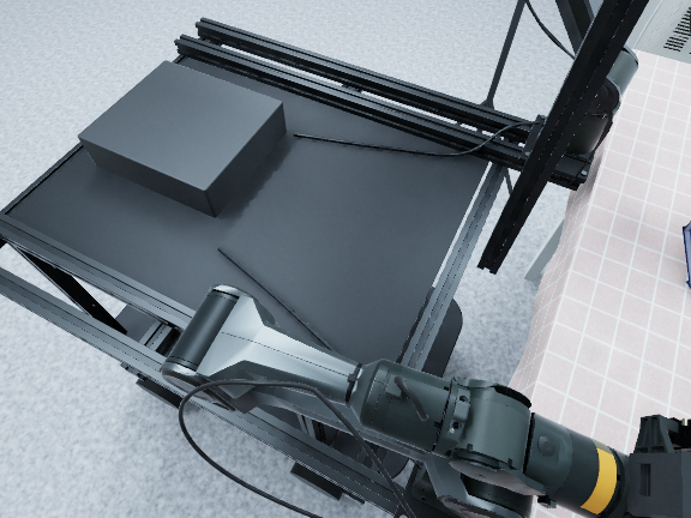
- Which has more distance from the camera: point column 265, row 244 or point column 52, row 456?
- Point column 52, row 456
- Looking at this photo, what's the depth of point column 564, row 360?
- About 607 mm
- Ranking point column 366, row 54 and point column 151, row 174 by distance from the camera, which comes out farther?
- Point column 366, row 54
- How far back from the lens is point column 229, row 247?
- About 720 mm
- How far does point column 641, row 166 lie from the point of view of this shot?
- About 792 mm
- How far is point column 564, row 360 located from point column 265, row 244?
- About 460 mm
